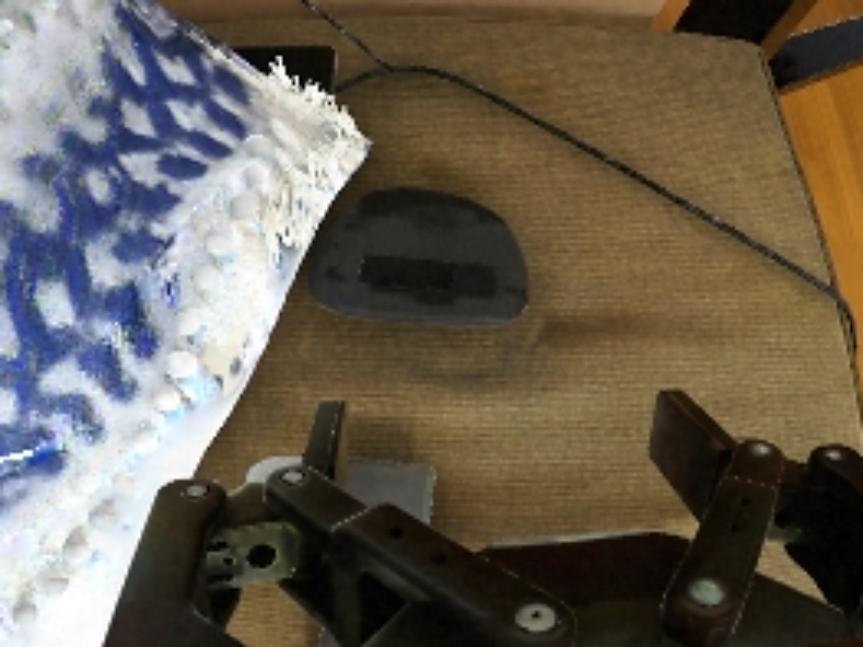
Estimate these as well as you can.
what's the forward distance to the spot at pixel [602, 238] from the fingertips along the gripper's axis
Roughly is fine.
Around 16 centimetres to go.
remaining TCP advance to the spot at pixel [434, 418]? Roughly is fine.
12 centimetres forward.
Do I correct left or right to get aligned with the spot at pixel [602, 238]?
That's right.
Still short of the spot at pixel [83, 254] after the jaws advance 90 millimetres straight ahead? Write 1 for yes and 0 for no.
0
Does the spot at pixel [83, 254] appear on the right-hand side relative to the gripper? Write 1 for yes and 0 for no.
0
